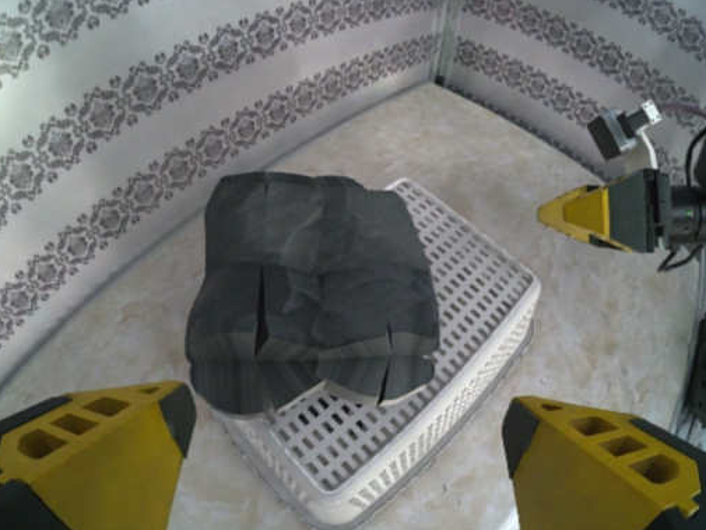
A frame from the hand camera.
Q: What's the depth of the white plastic basket at (348, 501) in this frame?
A: 210 millimeters
Q: Not the pixel distance, the real one: how far is point (179, 122) from the white plastic basket at (348, 501)?
A: 455 millimeters
Q: Estimate the distance that separates point (576, 361) and point (92, 375).
A: 603 millimeters
Q: From where this photo was taken, how far away is point (160, 372)?
A: 345 millimeters
Q: Can you tell me which is farther away, point (646, 217) or point (112, 382)?
A: point (112, 382)
Q: Guess how far point (179, 122) is from the lens.
A: 386 millimeters
